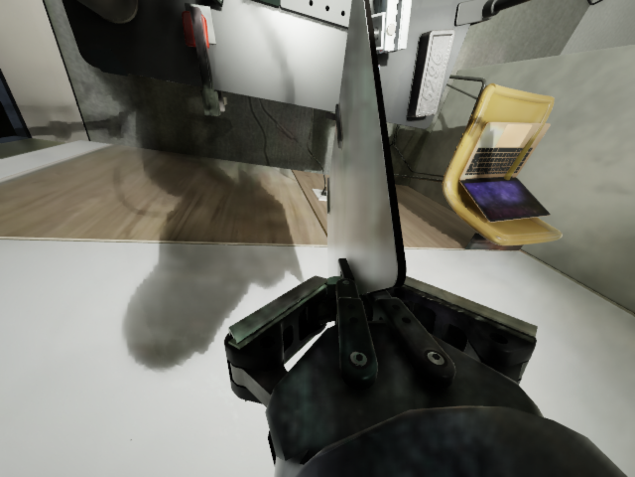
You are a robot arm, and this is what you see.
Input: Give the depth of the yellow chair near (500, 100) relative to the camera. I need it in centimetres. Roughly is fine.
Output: ~69 centimeters
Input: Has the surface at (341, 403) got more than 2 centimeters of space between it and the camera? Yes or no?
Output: Yes
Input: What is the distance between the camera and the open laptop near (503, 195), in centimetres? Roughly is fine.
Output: ~82 centimeters
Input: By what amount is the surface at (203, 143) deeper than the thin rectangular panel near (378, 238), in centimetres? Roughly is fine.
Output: ~108 centimeters
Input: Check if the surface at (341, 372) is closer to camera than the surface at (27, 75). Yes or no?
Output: Yes
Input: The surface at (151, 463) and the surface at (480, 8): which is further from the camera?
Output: The surface at (480, 8)
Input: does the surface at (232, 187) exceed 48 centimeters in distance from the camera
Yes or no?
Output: Yes
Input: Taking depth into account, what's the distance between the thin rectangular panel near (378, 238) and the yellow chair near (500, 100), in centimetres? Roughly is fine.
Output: ~96 centimeters
